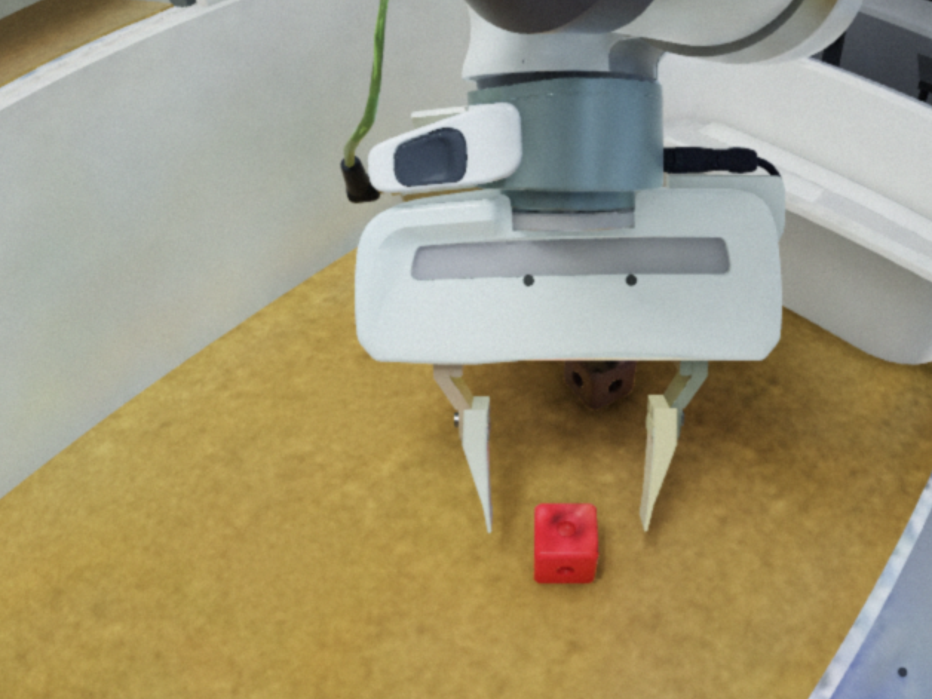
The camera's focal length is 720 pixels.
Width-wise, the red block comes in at 33 mm.
